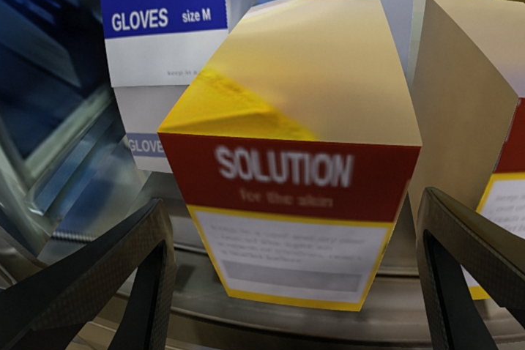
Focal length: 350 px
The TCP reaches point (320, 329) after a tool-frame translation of 1.7 centimetres to the right, 9.3 centimetres down and 1.1 centimetres forward.
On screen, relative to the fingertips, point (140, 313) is lower.
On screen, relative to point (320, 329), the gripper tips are higher.
